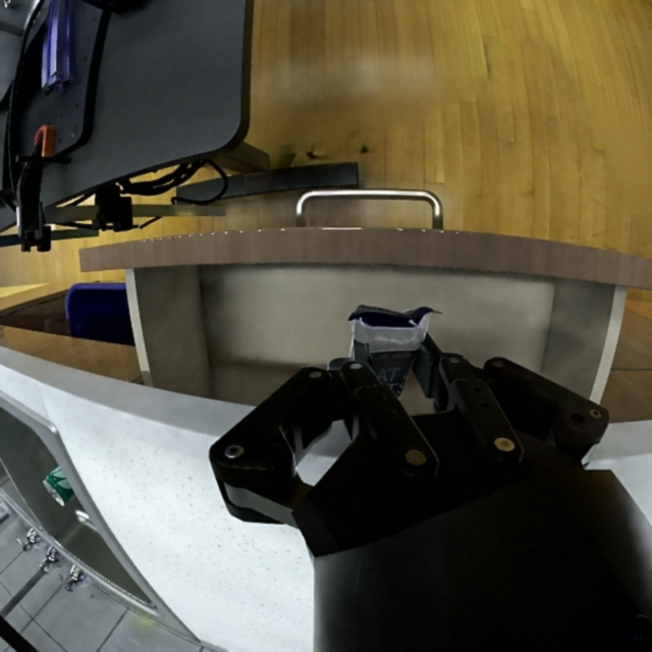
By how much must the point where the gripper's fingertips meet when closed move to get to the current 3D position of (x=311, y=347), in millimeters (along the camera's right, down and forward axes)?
(-48, 10, 140)

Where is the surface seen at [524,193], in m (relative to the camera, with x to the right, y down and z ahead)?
(0.597, -0.400, 0.785)

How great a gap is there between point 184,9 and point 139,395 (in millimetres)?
299

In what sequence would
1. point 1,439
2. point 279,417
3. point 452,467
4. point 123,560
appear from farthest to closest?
point 1,439
point 123,560
point 279,417
point 452,467

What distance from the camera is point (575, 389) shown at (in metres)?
0.20

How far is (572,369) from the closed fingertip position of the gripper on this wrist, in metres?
0.17

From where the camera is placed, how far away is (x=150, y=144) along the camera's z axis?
0.18m

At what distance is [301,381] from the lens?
0.12 metres

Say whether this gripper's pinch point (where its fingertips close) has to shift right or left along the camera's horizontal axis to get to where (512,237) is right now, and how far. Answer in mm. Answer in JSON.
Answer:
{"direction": "right", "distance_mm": 59}

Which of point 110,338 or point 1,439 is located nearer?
point 1,439

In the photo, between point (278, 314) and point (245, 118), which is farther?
point (278, 314)

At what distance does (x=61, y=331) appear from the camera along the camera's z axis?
90.9cm

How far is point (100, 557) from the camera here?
0.44 meters

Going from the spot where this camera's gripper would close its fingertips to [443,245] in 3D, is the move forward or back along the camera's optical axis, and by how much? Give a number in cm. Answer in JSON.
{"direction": "back", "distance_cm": 2.5}

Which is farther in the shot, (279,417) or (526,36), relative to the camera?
(526,36)

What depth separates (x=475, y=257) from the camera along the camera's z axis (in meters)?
0.14

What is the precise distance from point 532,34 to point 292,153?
3.117ft

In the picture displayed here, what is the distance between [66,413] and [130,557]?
0.738 ft

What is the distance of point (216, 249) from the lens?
0.569ft

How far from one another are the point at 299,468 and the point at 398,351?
0.254 ft

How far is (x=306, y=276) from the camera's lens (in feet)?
0.96

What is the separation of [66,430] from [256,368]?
8.04 inches

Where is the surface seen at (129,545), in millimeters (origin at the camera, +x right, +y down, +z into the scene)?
(-220, 246, 254)

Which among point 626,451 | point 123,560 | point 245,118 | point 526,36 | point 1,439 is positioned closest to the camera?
point 626,451

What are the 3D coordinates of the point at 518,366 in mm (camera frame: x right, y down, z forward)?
(80, 17, 117)

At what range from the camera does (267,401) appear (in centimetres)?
10.3

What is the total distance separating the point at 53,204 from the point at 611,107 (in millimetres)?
1432
